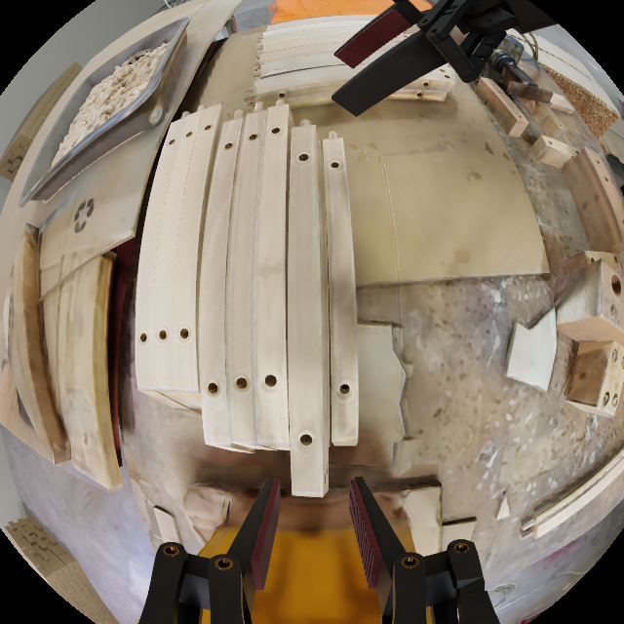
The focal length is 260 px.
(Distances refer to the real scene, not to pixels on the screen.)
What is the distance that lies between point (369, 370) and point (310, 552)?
18.3cm

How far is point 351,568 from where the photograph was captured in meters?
0.138

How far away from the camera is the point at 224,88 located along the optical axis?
31.4cm

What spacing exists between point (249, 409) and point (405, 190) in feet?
0.825

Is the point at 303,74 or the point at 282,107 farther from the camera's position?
the point at 303,74

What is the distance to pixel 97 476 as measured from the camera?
0.569ft

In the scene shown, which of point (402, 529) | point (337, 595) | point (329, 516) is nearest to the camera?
point (337, 595)

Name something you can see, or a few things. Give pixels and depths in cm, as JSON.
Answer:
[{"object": "small wooden block", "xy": [592, 372], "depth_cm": 16.0}, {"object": "pale wooden slat", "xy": [306, 300], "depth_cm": 15.5}]

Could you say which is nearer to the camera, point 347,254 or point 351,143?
point 347,254

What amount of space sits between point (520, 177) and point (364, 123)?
0.213 meters

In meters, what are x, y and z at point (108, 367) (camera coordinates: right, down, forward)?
(-0.225, 0.061, 0.224)

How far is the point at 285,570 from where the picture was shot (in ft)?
0.467

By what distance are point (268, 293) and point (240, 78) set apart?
43.4 centimetres

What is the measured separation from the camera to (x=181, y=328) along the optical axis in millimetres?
164

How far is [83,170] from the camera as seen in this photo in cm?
22.8

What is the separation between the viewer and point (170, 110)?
233 millimetres

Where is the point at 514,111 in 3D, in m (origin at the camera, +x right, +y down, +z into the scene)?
(0.284, -0.281, 0.209)

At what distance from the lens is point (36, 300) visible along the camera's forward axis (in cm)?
21.0
